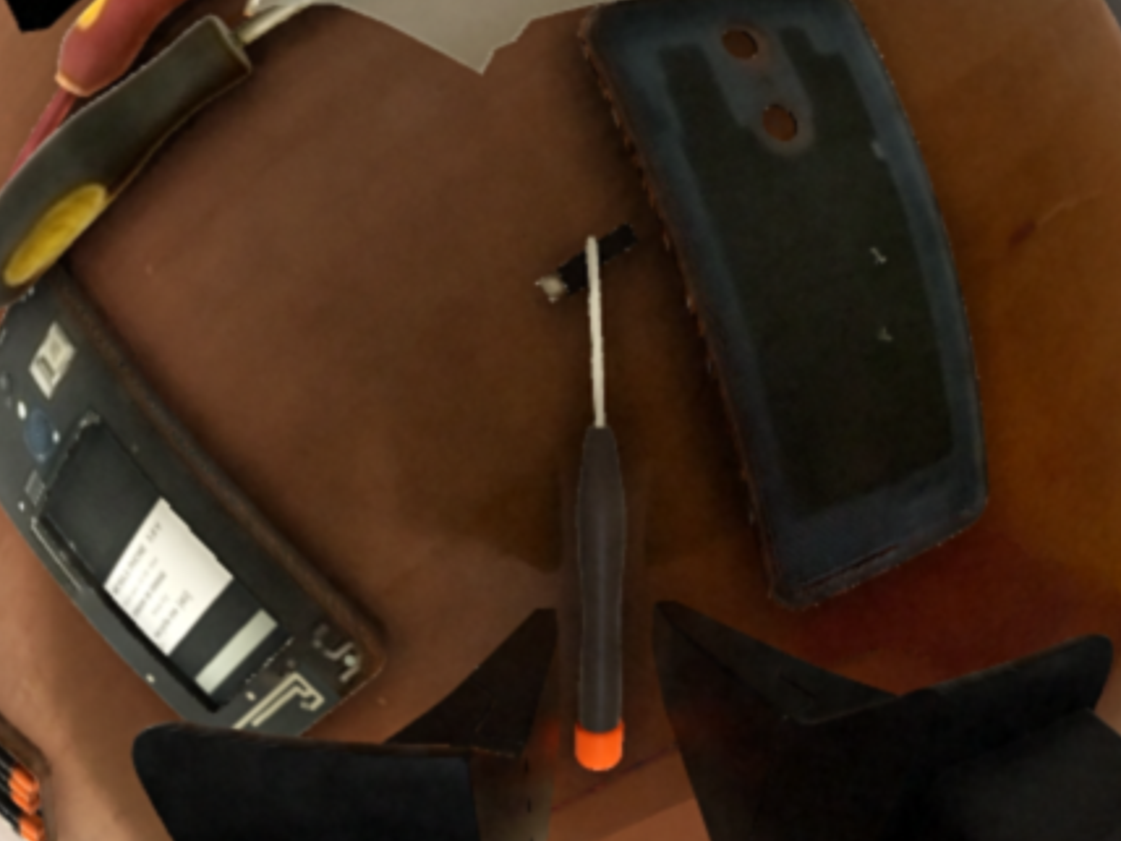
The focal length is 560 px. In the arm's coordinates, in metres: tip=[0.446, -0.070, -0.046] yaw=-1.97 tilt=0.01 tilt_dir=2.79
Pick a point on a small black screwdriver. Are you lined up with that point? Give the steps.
Small black screwdriver: pixel (594, 523)
Where the gripper would land: (599, 608)
Gap right in the picture ≈ -0.001 m
Gap up in the picture ≈ 0.019 m
Picture right, in the arm's axes = (cos(yaw), sin(yaw)) = (cos(-1.97), sin(-1.97)) = (-0.389, -0.921)
Picture up, in the arm's axes = (-sin(yaw), cos(yaw)) = (0.921, -0.389)
Move = gap right × picture right + gap up × picture up = -0.001 × (-0.389, -0.921) + 0.019 × (0.921, -0.389) = (0.018, -0.006) m
Goal = tip + move = (0.446, -0.070) + (0.018, -0.006) = (0.464, -0.076) m
Length of the move = √(0.018² + (-0.006)²) = 0.019 m
Lined up (within 0.02 m)? 0.019 < 0.02, so yes
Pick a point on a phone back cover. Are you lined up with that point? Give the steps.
Phone back cover: pixel (866, 494)
Where the gripper would land: (599, 608)
Gap right in the picture ≈ 0.066 m
Gap up in the picture ≈ 0.018 m
Picture right, in the arm's axes = (cos(yaw), sin(yaw)) = (cos(-1.97), sin(-1.97)) = (-0.389, -0.921)
Picture up, in the arm's axes = (-sin(yaw), cos(yaw)) = (0.921, -0.389)
Move = gap right × picture right + gap up × picture up = 0.066 × (-0.389, -0.921) + 0.018 × (0.921, -0.389) = (-0.009, -0.068) m
Goal = tip + move = (0.446, -0.070) + (-0.009, -0.068) = (0.437, -0.138) m
Length of the move = √((-0.009)² + (-0.068)²) = 0.069 m
Lined up (within 0.02 m)? 0.069 ≥ 0.02, so no
